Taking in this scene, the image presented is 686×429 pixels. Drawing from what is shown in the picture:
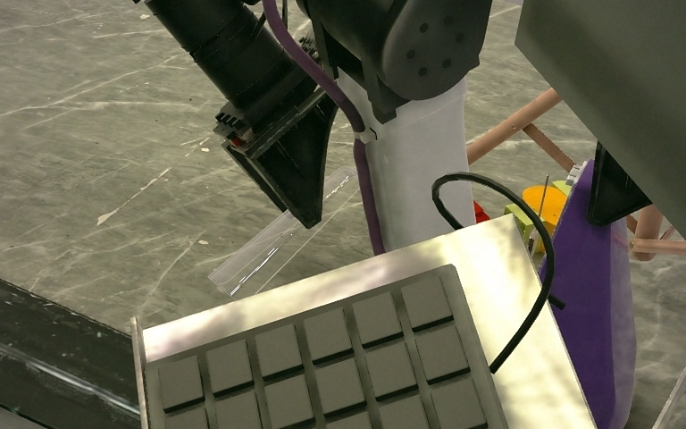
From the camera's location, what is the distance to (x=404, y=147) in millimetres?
863

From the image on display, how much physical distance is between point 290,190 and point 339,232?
16.2 centimetres

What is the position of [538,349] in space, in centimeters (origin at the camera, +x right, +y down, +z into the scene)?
(7.7, 5.4, 63.2)

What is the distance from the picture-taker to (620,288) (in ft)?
3.64

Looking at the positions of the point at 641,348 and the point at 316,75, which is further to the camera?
the point at 641,348

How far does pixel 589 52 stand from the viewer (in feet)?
1.64

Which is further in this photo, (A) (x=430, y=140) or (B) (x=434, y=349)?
(A) (x=430, y=140)

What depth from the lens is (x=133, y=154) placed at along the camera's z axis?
1.42m

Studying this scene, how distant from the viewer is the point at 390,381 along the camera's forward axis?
2.039 ft

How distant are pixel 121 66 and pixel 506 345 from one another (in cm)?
98.6

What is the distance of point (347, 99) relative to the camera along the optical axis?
854mm

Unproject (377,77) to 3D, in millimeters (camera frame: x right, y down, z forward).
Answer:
(18, -70, 813)

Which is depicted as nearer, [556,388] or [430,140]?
[556,388]

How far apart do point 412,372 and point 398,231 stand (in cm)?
29.4

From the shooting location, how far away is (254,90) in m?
1.18

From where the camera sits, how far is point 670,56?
458 mm

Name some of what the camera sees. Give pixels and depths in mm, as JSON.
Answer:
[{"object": "black cable", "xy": [502, 356], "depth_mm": 616}, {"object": "pink music stand", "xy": [535, 106], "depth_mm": 1252}]

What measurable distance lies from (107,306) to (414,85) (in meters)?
0.49
